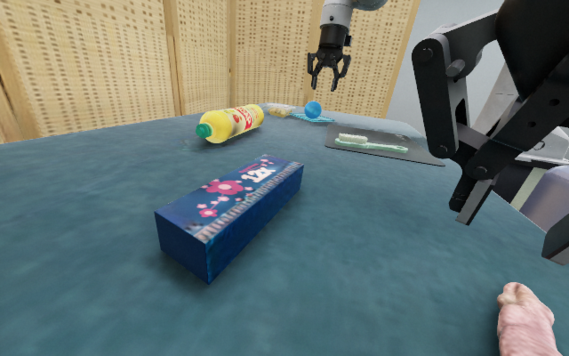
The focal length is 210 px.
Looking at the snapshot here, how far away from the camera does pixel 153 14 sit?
69.0cm

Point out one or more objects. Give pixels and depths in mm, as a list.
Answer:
- lumpy pink stick (517, 314): 120 mm
- light green brush (339, 141): 480 mm
- dark blue box (260, 189): 188 mm
- yellow bottle (236, 123): 416 mm

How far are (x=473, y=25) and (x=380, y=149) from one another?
42.8 centimetres

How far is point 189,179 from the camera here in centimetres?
26.6

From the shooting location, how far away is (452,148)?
107 millimetres

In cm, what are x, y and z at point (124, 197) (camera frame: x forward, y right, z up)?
(21.6, -16.3, -1.9)

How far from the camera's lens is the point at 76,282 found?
130 millimetres

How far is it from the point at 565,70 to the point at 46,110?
31.29 inches

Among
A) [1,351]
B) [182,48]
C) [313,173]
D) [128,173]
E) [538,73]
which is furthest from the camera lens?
[182,48]

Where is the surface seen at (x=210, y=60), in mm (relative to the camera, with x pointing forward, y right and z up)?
(1024, -358, 564)

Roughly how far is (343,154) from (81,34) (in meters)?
0.709

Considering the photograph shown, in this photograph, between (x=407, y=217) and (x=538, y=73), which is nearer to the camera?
(x=538, y=73)

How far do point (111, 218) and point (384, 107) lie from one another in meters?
1.391

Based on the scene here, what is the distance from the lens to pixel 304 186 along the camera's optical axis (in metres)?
0.282

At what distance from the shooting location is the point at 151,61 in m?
0.720

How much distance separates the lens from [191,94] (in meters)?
0.936

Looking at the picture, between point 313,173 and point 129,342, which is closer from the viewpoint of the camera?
point 129,342

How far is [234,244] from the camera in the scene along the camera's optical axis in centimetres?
15.2
